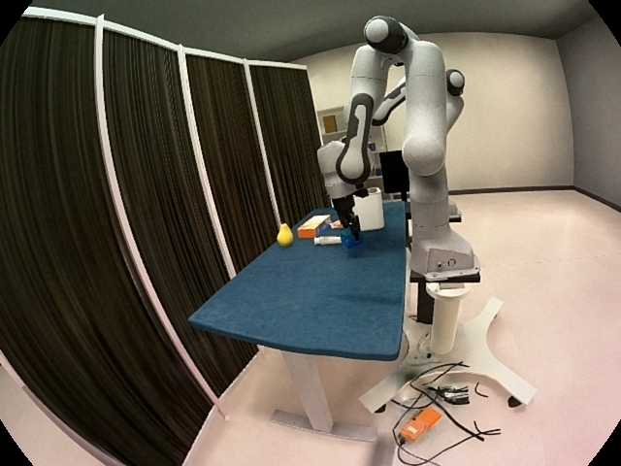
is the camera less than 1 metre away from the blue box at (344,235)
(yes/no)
Yes

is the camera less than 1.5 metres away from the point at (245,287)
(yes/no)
Yes

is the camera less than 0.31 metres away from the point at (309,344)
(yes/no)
No

